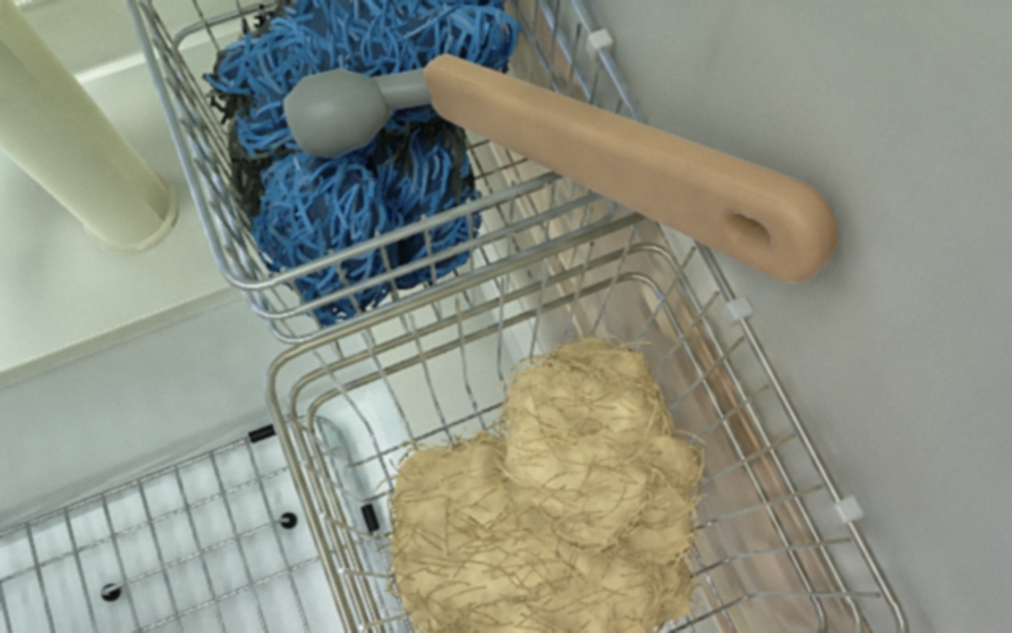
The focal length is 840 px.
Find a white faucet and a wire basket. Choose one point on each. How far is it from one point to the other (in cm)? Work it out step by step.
White faucet: at (43, 119), depth ≈ 33.0 cm
Wire basket: at (430, 295), depth ≈ 18.6 cm
Offset in the image plane ≈ 18.0 cm
Depth offset = 33.0 - 18.6 = 14.4 cm
Total distance = √(offset in the image plane² + depth offset²) = √(18.0² + 14.4²) = 23.1 cm
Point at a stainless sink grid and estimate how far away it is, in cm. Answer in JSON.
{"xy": [106, 591], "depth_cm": 59.6}
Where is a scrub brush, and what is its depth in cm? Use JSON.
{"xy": [682, 182], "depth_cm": 15.4}
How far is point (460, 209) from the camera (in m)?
0.189
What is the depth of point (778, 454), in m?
0.197
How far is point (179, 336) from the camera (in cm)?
46.3
